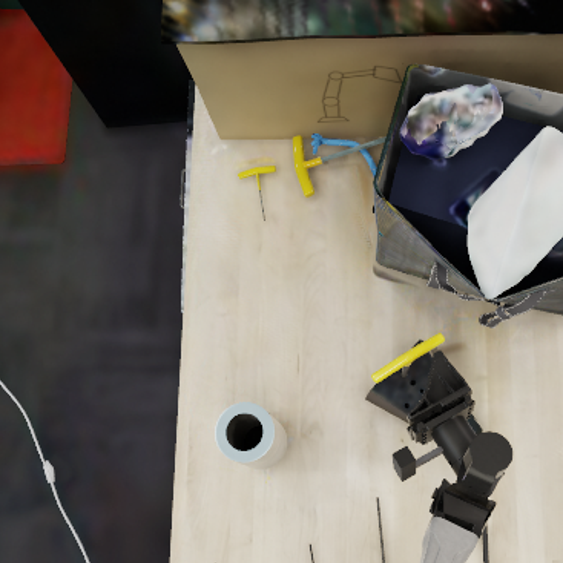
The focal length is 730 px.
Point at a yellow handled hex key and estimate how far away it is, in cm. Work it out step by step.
Location: (419, 348)
Edges: (377, 383), (444, 338)
Apparent size = √((444 − 377)² + (383 − 338)²) = 81 px
Real size ≈ 12.6 cm
Depth = focal length × real size / apparent size = 730 × 12.6 / 81 = 113.6 cm
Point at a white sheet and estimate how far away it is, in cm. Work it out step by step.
Location: (505, 218)
Edges: (494, 181), (559, 240)
Apparent size = √((559 − 494)² + (240 − 181)²) = 88 px
Real size ≈ 13.2 cm
Depth = focal length × real size / apparent size = 730 × 13.2 / 88 = 109.5 cm
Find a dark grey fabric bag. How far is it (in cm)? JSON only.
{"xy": [448, 112], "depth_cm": 109.1}
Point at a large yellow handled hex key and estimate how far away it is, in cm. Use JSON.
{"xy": [302, 178], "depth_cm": 144.2}
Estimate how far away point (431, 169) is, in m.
1.169
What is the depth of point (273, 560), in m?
1.313
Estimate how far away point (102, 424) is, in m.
2.338
